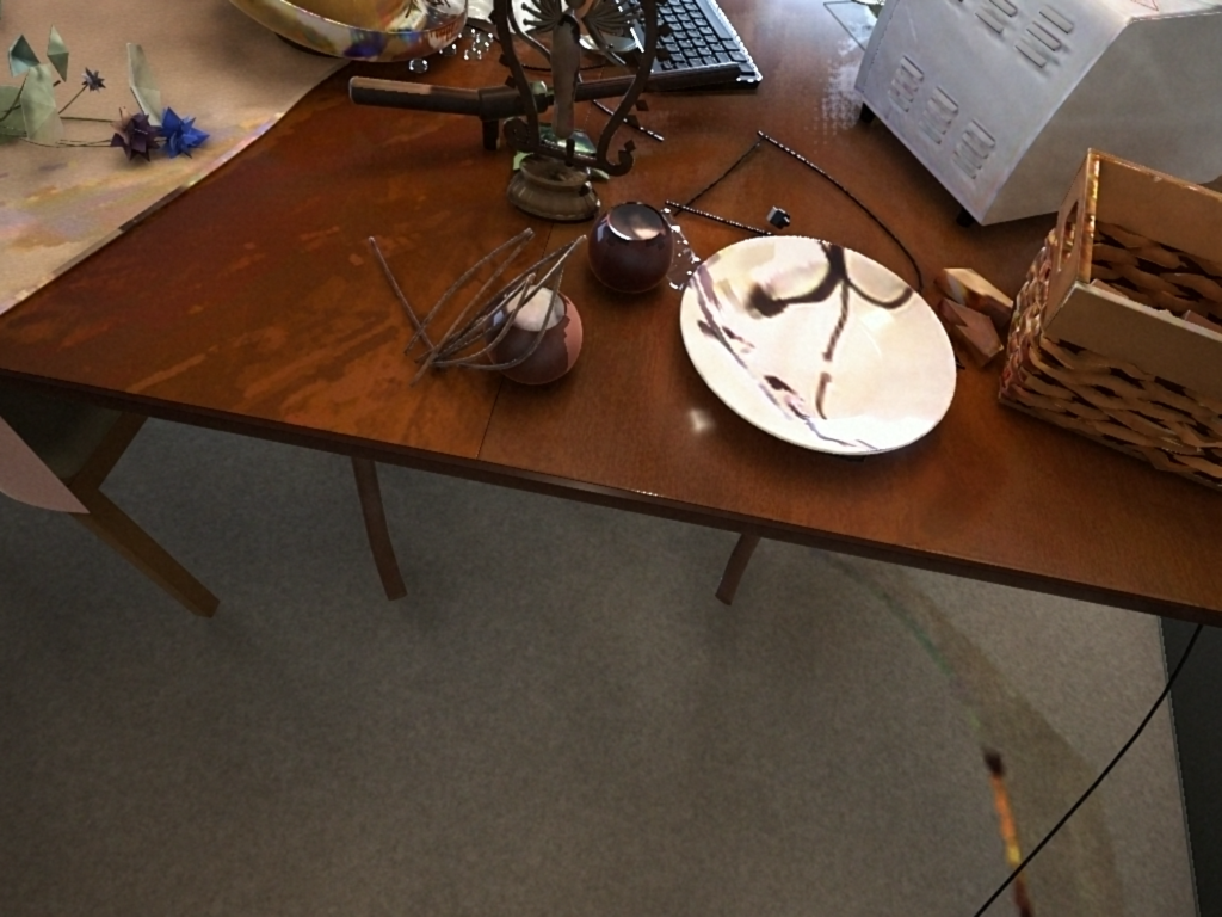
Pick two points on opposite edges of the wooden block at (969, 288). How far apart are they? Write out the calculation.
Real span ≈ 7.2 cm
Edge pixels: (942, 268), (1008, 319)
Span in the image = √((1008 − 942)² + (319 − 268)²) = 83 px
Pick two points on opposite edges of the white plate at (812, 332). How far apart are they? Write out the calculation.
Real span ≈ 22.1 cm
Edge pixels: (688, 280), (947, 410)
Span in the image = √((947 − 688)² + (410 − 280)²) = 290 px
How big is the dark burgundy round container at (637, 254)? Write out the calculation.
Real span ≈ 7.3 cm
Edge pixels: (630, 202), (630, 292)
Span in the image = 292 − 202 = 90 px
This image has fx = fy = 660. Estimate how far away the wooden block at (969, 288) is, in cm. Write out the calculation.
Distance from the camera = focal length × real span / span in the image = 660 × 7.2 / 83 = 57.3 cm
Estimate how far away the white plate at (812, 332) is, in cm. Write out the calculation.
Distance from the camera = focal length × real span / span in the image = 660 × 22.1 / 290 = 50.3 cm
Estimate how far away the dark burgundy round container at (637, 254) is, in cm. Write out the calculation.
Distance from the camera = focal length × real span / span in the image = 660 × 7.3 / 90 = 53.5 cm
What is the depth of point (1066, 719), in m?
1.196
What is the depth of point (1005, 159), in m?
0.586
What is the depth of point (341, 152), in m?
0.612
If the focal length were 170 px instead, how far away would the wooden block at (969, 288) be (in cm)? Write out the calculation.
Distance from the camera = focal length × real span / span in the image = 170 × 7.2 / 83 = 14.7 cm
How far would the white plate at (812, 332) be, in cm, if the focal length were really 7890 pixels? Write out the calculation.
Distance from the camera = focal length × real span / span in the image = 7890 × 22.1 / 290 = 601.3 cm
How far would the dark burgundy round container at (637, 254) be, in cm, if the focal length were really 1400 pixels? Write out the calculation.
Distance from the camera = focal length × real span / span in the image = 1400 × 7.3 / 90 = 113.6 cm
